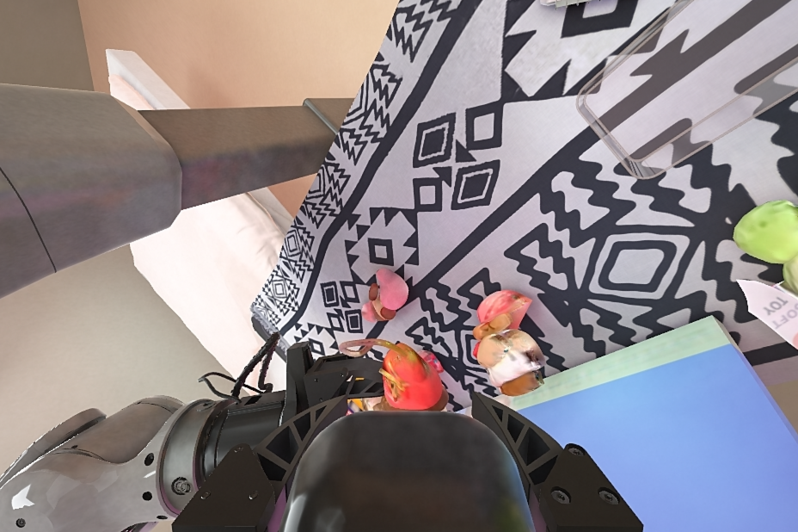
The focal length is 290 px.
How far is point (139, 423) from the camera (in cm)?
24.3
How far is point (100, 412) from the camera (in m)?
0.250
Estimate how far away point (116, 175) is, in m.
0.304
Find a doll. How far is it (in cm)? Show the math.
Location: (388, 282)
Edges: (369, 291), (403, 305)
Size in the image = √((403 - 369)² + (305 - 291)²) = 37 px
Real size ≈ 6.6 cm
Distance = focal length · real size / size in the image = 290 · 6.6 / 37 = 51.7 cm
